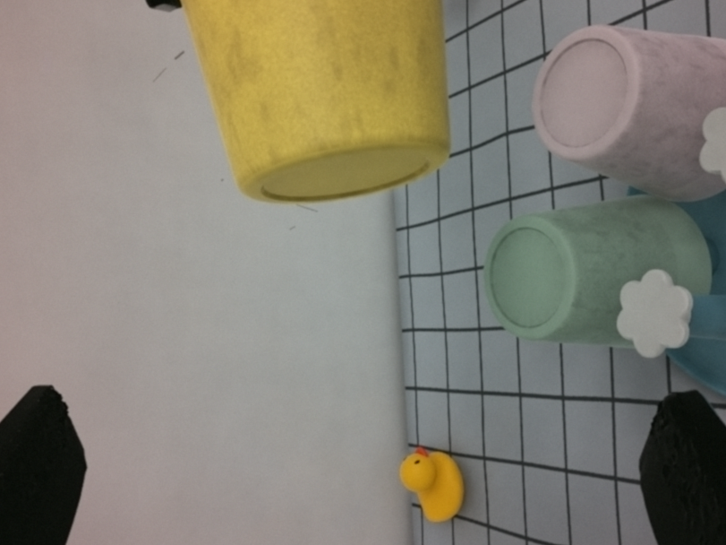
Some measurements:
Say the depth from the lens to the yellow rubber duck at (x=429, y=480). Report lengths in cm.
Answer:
53.3cm
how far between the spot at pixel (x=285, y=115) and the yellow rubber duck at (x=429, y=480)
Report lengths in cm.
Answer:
42.4cm
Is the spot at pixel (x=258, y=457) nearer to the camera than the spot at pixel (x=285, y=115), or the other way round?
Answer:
the spot at pixel (x=285, y=115)
